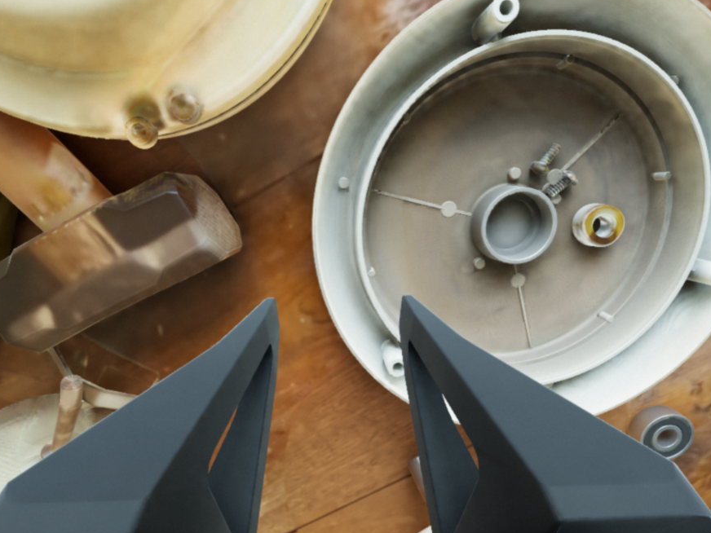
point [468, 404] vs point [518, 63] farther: point [518, 63]
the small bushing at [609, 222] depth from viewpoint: 7 in
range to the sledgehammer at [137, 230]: 5 in
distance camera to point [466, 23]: 6 in
